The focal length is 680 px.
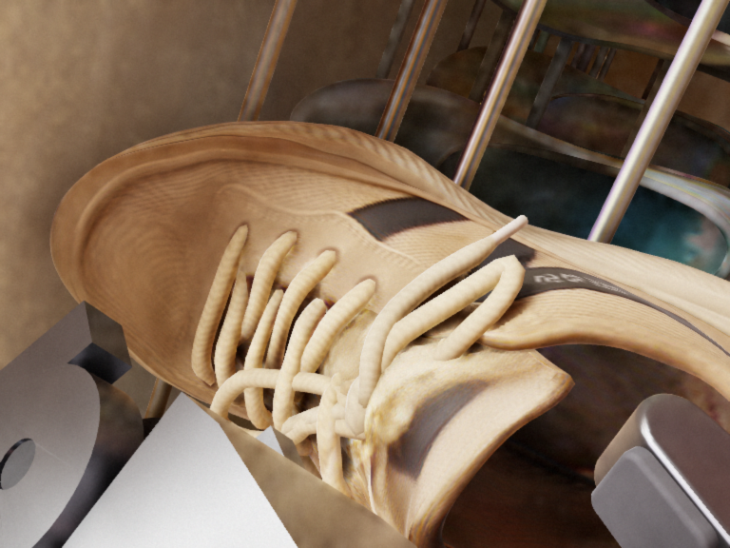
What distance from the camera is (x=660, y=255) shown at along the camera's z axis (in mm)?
369

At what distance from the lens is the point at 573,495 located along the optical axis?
9.38 inches

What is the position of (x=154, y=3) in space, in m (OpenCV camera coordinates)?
(-0.089, -0.114, 0.286)

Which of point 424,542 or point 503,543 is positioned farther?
point 503,543

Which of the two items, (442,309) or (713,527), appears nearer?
(713,527)

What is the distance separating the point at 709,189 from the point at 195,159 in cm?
23.9

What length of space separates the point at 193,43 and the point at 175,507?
0.322 meters

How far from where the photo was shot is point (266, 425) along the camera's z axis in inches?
8.62

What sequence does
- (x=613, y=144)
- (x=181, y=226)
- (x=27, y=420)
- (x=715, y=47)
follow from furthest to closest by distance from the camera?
(x=613, y=144), (x=715, y=47), (x=181, y=226), (x=27, y=420)

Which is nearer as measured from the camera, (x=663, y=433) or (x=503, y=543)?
(x=663, y=433)

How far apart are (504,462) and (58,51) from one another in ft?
0.734

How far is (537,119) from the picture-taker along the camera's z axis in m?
0.399

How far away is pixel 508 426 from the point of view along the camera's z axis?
15.1 cm

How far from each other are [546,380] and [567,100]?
1.422 feet

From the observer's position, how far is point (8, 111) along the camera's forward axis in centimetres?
24.2

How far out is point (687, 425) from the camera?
10.9 centimetres

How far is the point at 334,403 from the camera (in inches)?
7.42

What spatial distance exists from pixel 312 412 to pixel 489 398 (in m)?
0.057

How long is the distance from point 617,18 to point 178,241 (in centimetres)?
24.6

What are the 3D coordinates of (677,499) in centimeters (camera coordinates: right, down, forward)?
(4.7, 3.4, 10.1)

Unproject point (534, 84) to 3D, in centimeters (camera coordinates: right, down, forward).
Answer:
(12.6, -14.1, 50.5)

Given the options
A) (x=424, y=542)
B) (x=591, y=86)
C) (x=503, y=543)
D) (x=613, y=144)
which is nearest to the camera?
(x=424, y=542)

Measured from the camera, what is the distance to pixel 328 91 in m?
0.380
